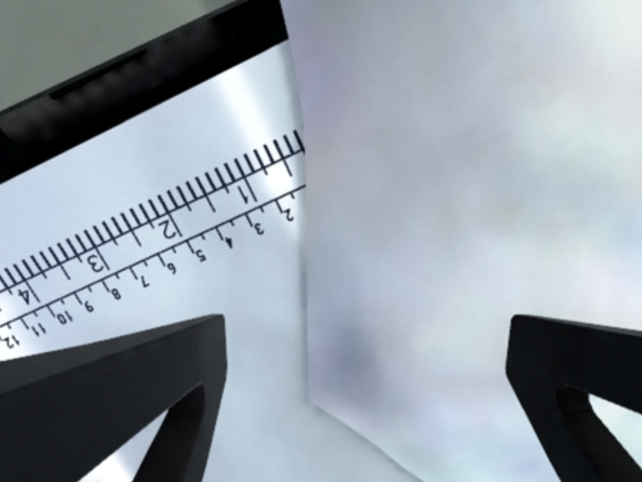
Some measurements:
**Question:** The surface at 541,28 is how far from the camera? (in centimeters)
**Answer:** 8.5 cm

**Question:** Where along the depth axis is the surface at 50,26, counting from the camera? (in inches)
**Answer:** 13.1 in

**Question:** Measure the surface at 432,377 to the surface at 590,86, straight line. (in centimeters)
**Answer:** 9.5 cm

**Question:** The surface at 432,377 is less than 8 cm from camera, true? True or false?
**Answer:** false

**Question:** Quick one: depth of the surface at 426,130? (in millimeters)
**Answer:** 92 mm

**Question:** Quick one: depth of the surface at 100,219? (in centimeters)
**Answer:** 10.0 cm

